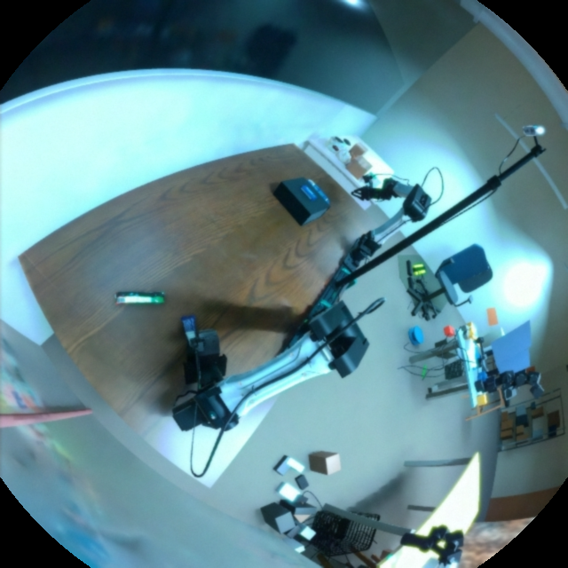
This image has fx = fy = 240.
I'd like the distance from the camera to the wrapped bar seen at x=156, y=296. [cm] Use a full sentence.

The image puts the wrapped bar seen at x=156, y=296 at a depth of 54.9 cm.

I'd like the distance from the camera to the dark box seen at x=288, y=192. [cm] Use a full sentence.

The image puts the dark box seen at x=288, y=192 at a depth of 96.5 cm.

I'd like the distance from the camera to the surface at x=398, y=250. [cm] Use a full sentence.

The image puts the surface at x=398, y=250 at a depth of 68.9 cm.

